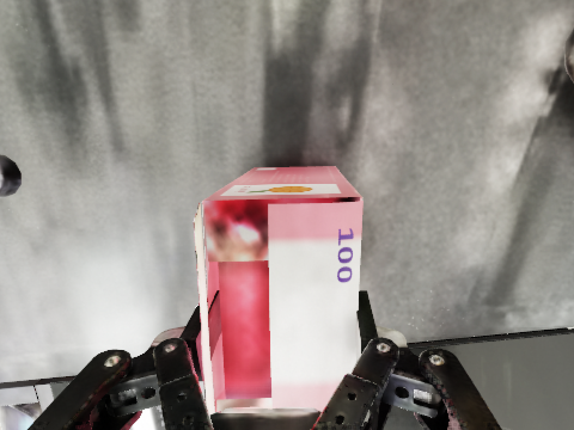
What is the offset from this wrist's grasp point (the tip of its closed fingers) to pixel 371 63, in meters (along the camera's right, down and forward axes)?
(0.066, -0.164, 0.093)

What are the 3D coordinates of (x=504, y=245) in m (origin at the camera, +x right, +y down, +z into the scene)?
(0.187, 0.026, 0.298)

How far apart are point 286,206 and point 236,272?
0.146 ft

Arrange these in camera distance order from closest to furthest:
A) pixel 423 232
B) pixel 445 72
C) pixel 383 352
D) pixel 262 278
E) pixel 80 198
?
pixel 383 352 → pixel 262 278 → pixel 445 72 → pixel 423 232 → pixel 80 198

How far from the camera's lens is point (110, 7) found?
0.968 feet

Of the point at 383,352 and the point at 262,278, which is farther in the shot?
the point at 262,278

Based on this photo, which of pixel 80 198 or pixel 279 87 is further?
pixel 80 198

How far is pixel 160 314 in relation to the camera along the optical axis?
0.342 meters

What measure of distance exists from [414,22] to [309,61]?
86mm

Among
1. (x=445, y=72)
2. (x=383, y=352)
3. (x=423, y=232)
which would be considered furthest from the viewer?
(x=423, y=232)

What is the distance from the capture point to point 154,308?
1.120 feet

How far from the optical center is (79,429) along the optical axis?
11.6 cm

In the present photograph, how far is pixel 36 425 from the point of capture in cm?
11.2

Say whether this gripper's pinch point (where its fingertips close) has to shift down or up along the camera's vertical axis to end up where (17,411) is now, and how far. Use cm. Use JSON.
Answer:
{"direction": "down", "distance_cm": 15.1}

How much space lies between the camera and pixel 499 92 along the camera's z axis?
0.905ft

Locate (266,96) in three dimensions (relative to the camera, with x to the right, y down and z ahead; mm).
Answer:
(-16, -96, 295)

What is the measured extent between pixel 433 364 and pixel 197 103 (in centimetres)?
26.0

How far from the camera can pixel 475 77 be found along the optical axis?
27.6cm

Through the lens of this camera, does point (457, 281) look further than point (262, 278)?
Yes

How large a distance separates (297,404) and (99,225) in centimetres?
24.5

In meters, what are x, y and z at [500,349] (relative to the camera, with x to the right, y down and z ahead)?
(0.191, 0.120, 0.310)

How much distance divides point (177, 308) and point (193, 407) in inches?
9.54

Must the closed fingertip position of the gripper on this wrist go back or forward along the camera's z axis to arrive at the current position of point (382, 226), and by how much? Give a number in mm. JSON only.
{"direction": "forward", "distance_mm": 117}

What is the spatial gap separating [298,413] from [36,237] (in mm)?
320

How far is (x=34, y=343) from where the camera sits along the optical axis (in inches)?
14.17

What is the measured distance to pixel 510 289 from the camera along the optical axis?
0.305 meters

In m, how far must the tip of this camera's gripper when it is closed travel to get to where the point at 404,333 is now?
0.182
